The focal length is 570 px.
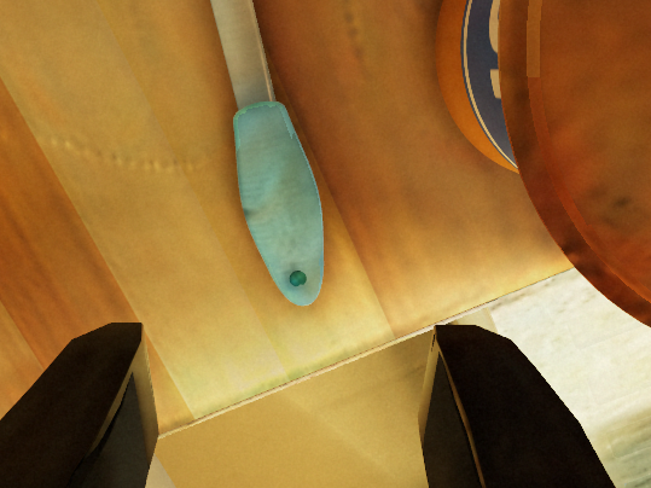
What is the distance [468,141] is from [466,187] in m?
0.01

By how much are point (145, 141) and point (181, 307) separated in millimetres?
44

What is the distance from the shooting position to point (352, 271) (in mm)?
147

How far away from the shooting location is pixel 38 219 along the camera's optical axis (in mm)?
139

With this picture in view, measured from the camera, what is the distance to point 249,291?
148mm

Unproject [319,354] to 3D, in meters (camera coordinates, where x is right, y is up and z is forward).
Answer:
(-0.002, -0.030, 0.154)

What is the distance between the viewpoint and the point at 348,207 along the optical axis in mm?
142

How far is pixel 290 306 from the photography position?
14.9 cm

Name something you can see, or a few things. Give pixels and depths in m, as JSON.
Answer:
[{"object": "ladle", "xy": [290, 232], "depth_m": 0.133}]

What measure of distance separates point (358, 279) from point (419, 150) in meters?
0.04

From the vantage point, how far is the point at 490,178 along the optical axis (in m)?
0.14

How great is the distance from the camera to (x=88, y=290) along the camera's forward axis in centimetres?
14.5

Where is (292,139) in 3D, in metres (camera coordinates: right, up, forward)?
(-0.007, 0.024, 0.129)

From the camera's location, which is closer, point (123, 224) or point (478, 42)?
point (478, 42)

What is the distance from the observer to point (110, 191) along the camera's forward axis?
13.8 cm

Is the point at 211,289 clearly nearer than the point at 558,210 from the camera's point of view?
No

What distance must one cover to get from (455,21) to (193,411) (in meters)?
0.12
